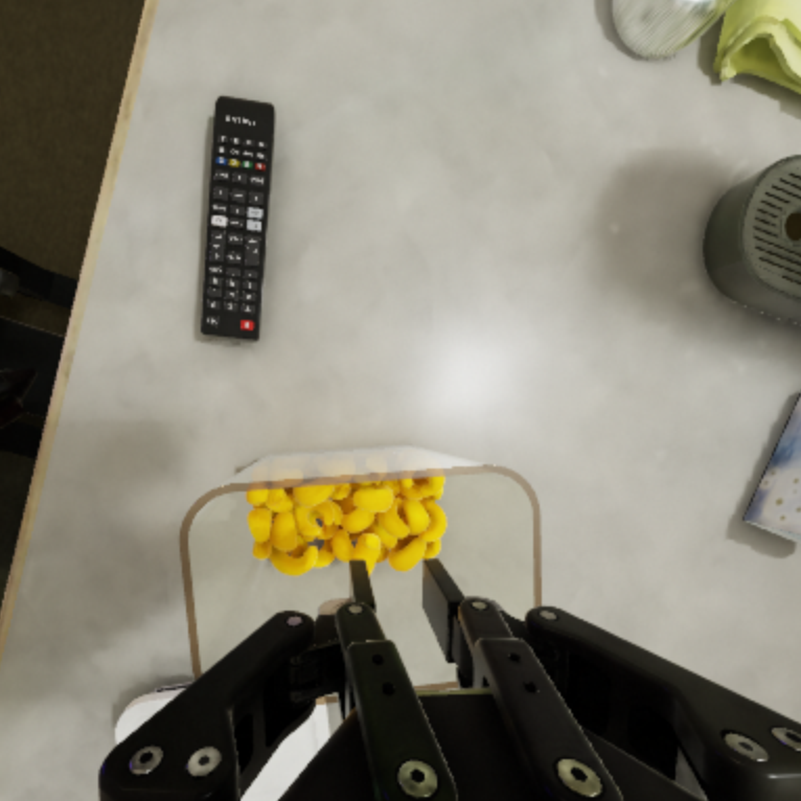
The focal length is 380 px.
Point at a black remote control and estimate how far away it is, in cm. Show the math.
Pixel: (247, 164)
Edge pixels: (231, 340), (246, 98)
Apparent span = √((246 - 231)² + (340 - 98)²) = 242 px
Actual span ≈ 16.7 cm
Distance = focal length · actual span / apparent span = 380 · 16.7 / 242 = 26.2 cm
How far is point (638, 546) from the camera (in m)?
0.343
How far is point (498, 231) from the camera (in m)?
0.307
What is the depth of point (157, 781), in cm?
6.2
